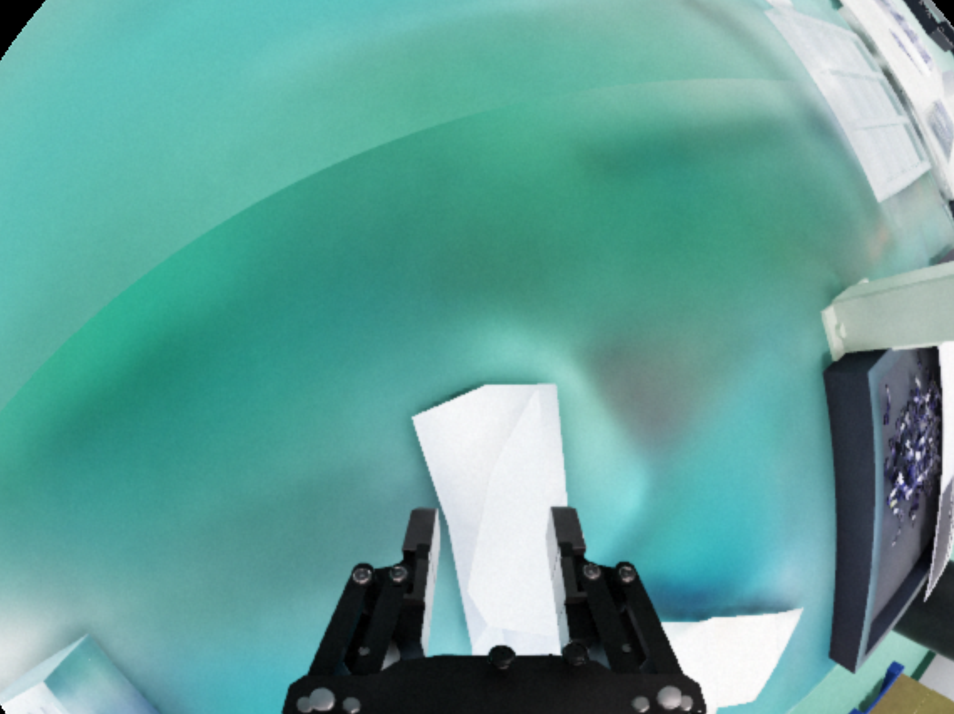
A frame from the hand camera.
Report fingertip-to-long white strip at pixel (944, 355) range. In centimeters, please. roughly 41.3 centimeters
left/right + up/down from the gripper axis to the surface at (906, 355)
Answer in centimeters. 34.2 centimeters right, then 2.7 centimeters up
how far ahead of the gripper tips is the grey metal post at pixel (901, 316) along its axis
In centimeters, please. roughly 5.8 centimeters
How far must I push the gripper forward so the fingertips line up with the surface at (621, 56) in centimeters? roughly 15.6 centimeters
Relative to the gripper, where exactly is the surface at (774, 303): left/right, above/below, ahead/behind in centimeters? 16.8 centimeters right, then 5.3 centimeters up, then 10.3 centimeters forward
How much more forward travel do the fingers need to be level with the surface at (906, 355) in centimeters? roughly 10.0 centimeters
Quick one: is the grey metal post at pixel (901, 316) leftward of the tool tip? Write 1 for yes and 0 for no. 0
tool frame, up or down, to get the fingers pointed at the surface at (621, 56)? up
